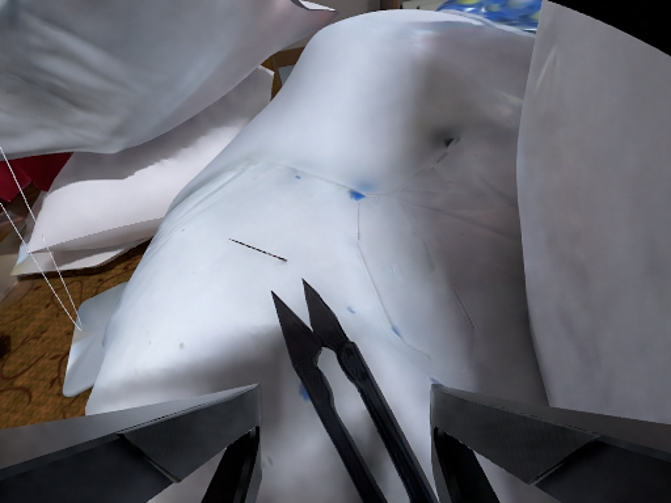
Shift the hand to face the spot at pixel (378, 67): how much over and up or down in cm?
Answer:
The move is 3.6 centimeters right and 19.2 centimeters up.
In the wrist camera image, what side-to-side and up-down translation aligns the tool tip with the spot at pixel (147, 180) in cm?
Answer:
Move the gripper 25.1 centimeters left and 11.2 centimeters up.
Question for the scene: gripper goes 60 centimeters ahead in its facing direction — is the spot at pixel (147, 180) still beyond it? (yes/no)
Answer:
no
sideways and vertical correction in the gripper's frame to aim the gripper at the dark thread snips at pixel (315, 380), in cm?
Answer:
The sideways and vertical offset from the gripper's axis to the dark thread snips at pixel (315, 380) is 1.1 centimeters left and 1.4 centimeters down.
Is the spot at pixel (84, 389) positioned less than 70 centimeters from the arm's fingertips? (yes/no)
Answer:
yes
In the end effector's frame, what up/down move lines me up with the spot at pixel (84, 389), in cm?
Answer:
The gripper's vertical error to the spot at pixel (84, 389), expressed in its own frame, is 13.3 centimeters down.
